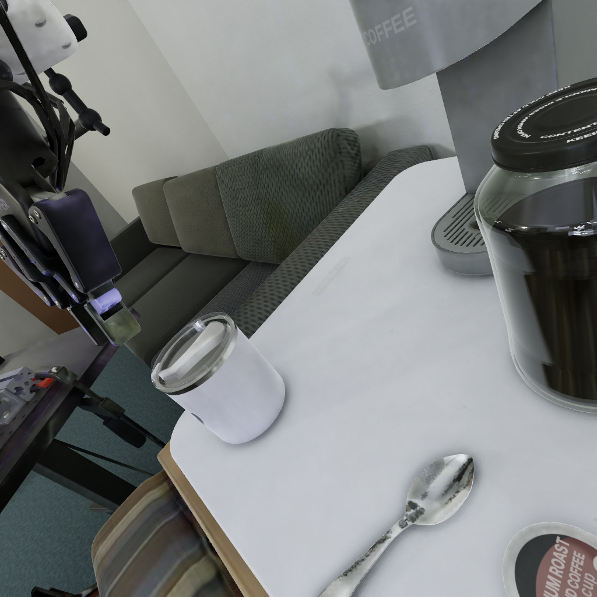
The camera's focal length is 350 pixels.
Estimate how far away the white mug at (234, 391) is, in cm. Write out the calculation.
Real span ≈ 8.4 cm
Edge pixels: (202, 423), (266, 360)
Span in pixels = √((266 - 202)² + (423 - 360)²) = 90 px
Depth = focal length × real span / span in pixels = 350 × 8.4 / 90 = 32.7 cm
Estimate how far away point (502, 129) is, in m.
0.172
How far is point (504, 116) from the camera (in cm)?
32.7
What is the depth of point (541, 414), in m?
0.237
